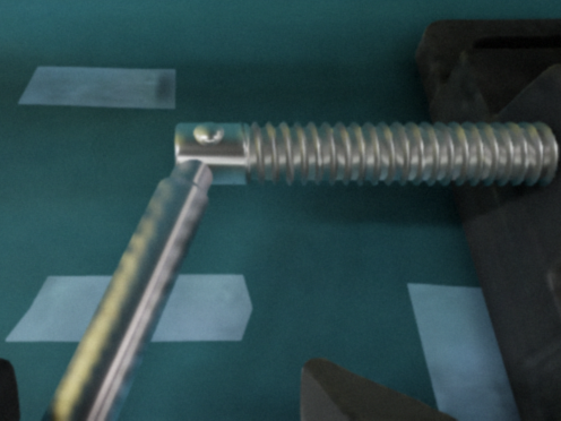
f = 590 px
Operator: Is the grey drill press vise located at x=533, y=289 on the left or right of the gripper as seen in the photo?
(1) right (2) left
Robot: 1
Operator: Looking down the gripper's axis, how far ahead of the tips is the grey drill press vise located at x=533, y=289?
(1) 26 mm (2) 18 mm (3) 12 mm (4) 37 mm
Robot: 4
